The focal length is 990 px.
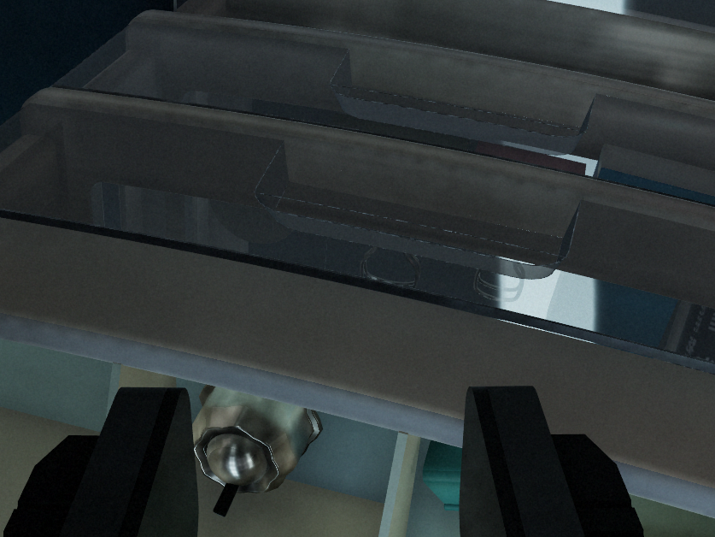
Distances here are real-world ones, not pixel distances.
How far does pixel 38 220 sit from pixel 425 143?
3.67 inches

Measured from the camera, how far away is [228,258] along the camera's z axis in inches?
7.86

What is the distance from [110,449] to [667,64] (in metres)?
0.278

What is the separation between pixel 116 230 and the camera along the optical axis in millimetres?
203

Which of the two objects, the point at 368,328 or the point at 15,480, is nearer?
the point at 368,328

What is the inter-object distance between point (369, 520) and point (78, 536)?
132 mm

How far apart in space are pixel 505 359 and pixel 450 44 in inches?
7.47

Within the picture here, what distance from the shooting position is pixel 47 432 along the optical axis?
22.4 centimetres

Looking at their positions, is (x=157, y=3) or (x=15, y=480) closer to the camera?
(x=15, y=480)

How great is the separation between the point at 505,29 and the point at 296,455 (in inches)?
7.52

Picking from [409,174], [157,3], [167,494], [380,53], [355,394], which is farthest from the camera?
[157,3]

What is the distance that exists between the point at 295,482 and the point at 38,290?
7.0 cm

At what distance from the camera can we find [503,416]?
0.099 metres

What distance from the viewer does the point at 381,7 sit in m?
0.341

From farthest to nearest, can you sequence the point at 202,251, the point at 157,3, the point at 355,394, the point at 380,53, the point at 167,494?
the point at 157,3, the point at 380,53, the point at 202,251, the point at 355,394, the point at 167,494

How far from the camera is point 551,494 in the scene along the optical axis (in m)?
0.089

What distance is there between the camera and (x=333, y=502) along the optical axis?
213 millimetres

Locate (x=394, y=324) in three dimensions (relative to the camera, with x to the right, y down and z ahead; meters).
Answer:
(0.007, 0.010, 0.182)

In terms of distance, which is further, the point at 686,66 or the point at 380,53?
the point at 686,66

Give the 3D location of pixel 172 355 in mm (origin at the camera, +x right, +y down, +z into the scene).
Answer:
(-32, 15, 174)

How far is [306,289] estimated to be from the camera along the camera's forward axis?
0.188 metres

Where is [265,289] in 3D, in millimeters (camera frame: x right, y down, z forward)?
(-17, 4, 187)

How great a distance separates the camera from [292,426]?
197 millimetres
